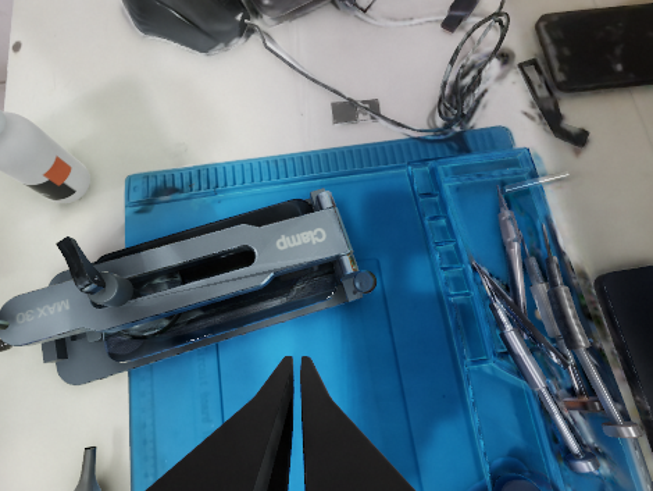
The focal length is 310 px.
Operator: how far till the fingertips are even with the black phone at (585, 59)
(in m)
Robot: about 0.215m
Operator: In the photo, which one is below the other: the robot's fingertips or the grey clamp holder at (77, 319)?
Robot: the robot's fingertips
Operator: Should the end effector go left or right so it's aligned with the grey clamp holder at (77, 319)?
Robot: left
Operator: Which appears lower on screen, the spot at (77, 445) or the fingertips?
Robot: the spot at (77, 445)
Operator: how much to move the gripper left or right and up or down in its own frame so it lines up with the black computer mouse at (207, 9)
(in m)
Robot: 0.077m to the left; 0.164m up
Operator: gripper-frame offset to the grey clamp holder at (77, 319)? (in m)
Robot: 0.121m to the left; 0.011m down; 0.047m forward
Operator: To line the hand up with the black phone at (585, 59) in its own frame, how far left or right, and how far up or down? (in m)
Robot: 0.221m to the right; 0.129m up
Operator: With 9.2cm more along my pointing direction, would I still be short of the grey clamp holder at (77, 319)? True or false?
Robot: false
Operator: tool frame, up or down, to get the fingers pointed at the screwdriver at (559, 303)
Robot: down
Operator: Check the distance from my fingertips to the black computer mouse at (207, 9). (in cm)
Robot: about 28.4cm
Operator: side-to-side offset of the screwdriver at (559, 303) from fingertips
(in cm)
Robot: 15.8cm to the right
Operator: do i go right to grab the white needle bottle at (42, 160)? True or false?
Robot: false
